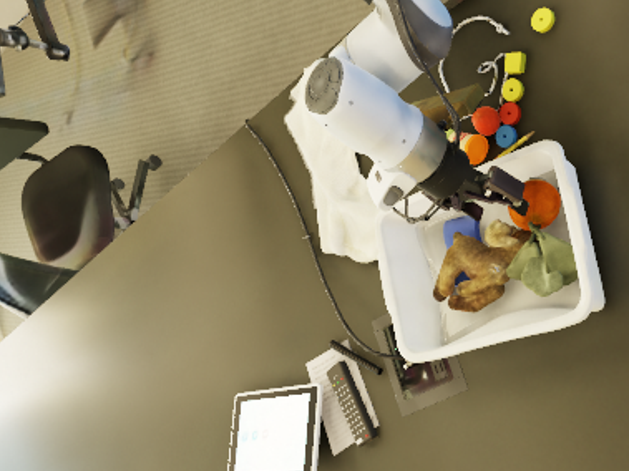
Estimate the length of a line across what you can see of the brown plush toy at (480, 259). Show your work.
True size ≈ 16.9 cm
Edges: (456, 310), (499, 220)
Size in pixels = √((499 - 456)² + (310 - 220)²) = 100 px
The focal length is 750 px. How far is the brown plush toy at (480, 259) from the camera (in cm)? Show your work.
Distance = focal length × true size / size in pixels = 750 × 16.9 / 100 = 126.7 cm
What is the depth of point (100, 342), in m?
2.043
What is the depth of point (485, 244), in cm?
125.5
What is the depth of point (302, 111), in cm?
148.8
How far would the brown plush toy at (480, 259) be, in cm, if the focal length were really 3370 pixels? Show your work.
Distance = focal length × true size / size in pixels = 3370 × 16.9 / 100 = 569.5 cm
